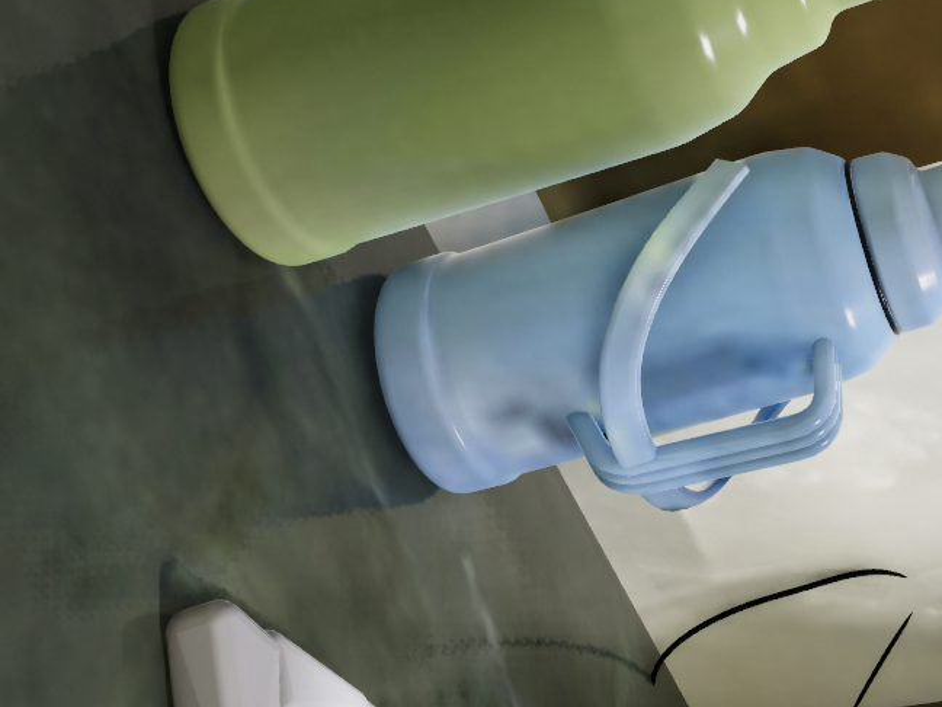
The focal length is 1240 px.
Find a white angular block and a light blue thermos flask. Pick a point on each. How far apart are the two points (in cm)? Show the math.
White angular block: pixel (221, 661), depth ≈ 55.4 cm
Light blue thermos flask: pixel (788, 277), depth ≈ 71.1 cm
Offset in the image plane ≈ 33.4 cm
Depth offset = 71.1 - 55.4 = 15.7 cm
Total distance = √(offset in the image plane² + depth offset²) = √(33.4² + 15.7²) = 36.9 cm
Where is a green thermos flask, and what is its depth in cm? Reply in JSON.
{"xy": [329, 96], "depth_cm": 63.2}
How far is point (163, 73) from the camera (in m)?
0.671
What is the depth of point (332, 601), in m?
0.700
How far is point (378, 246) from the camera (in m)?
0.863
